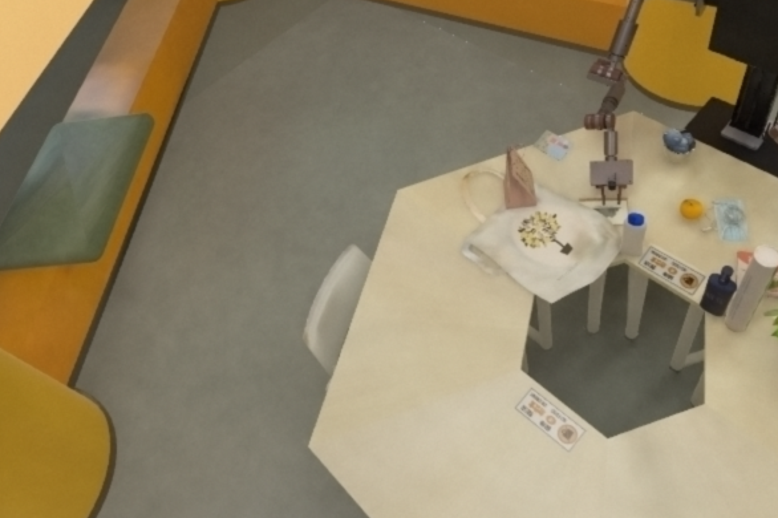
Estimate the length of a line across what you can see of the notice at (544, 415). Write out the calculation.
Actual size ~ 20.3 cm
Endpoints: (522, 397), (578, 442)
Apparent size = sqrt((578 - 522)**2 + (442 - 397)**2) = 72 px
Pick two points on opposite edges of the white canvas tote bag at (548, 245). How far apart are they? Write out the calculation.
Actual size ~ 55.0 cm
Endpoints: (468, 207), (603, 271)
Apparent size = sqrt((603 - 468)**2 + (271 - 207)**2) = 149 px
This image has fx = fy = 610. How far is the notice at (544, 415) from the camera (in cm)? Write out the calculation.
Depth = focal length * actual size / apparent size = 610 * 20.3 / 72 = 172.0 cm
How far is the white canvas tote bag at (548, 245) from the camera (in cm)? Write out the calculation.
Depth = focal length * actual size / apparent size = 610 * 55.0 / 149 = 225.2 cm
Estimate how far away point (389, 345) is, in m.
2.028
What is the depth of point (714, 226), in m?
2.104
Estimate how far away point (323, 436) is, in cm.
188.2
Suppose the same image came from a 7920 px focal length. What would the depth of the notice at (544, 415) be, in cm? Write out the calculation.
Depth = focal length * actual size / apparent size = 7920 * 20.3 / 72 = 2233.0 cm
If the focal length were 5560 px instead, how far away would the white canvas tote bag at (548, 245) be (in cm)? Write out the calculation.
Depth = focal length * actual size / apparent size = 5560 * 55.0 / 149 = 2052.3 cm
